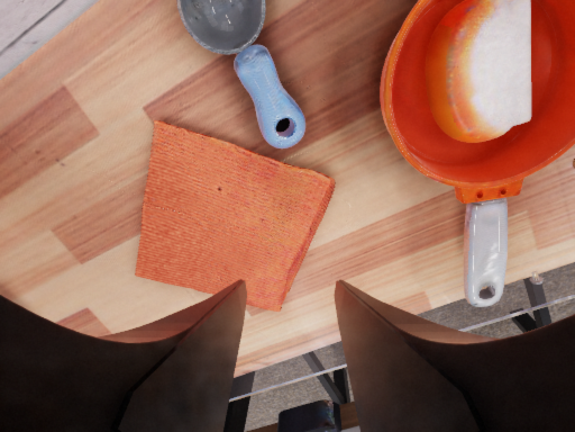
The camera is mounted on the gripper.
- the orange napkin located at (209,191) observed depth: 17.1 centimeters
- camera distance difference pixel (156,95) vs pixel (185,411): 9.5 centimeters
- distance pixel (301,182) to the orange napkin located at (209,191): 5.4 centimeters
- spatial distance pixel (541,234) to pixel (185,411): 20.8 centimeters
